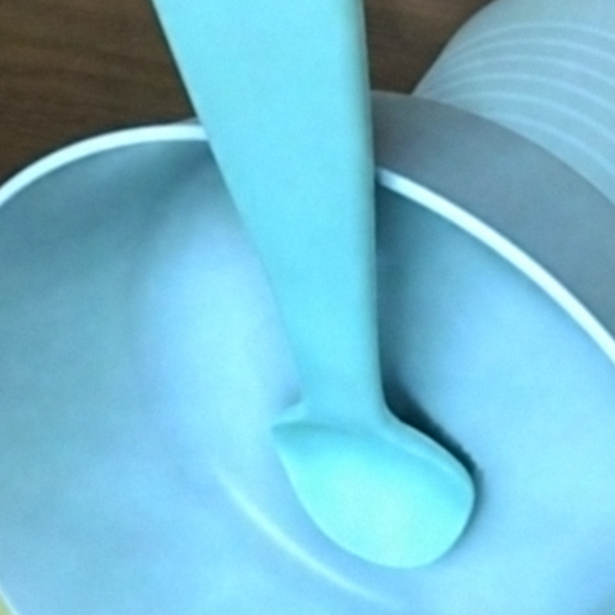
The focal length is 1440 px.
**Question:** Q: distance between the spot at (168, 419) and the mint green spoon at (293, 33) (cm)? Digits only.
**Answer:** 12.9

**Question:** Estimate the camera's range to the mint green spoon at (293, 33). Report lengths in cm. Digits only.
**Answer:** 13.0

**Question:** Compute the norm of the vector from the spot at (150, 574) to the spot at (67, 390). Report lengths in cm. Digits only.
**Answer:** 3.5

**Question:** I'm wondering how far the spot at (41, 502) is from the spot at (464, 411). Report lengths in cm. Digits only.
**Answer:** 6.9

**Question:** how far away is the spot at (530, 300) from the spot at (125, 171)
Report lengths in cm. Digits only.
**Answer:** 6.1

